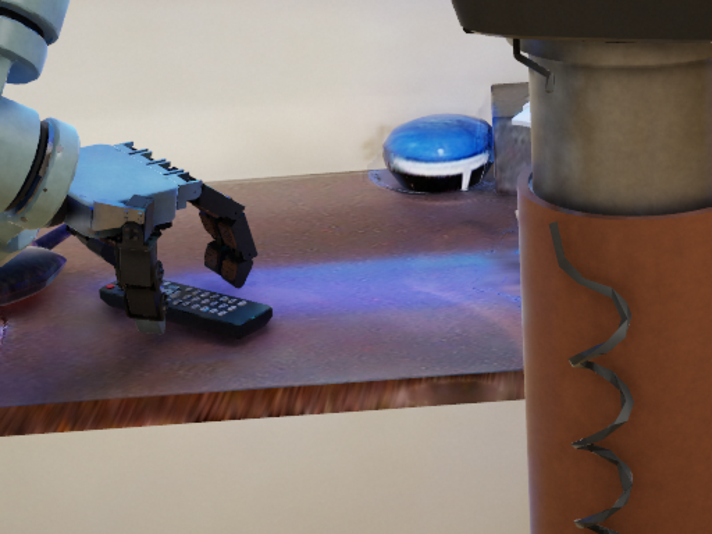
Q1. In terms of distance from the camera, does the spot at pixel (568, 224) exceed the black television remote control located at (210, 308)?
A1. No.

Q2. What's the depth to the spot at pixel (0, 146) (cm)?
A2. 123 centimetres.

Q3. If you stretched a string from the spot at pixel (568, 224) straight to the black television remote control located at (210, 308), how long would it be (cm)?
A3. 49 centimetres.

Q4. What's the distance to the spot at pixel (78, 373) from the camera position (cm)?
A4. 156 centimetres.

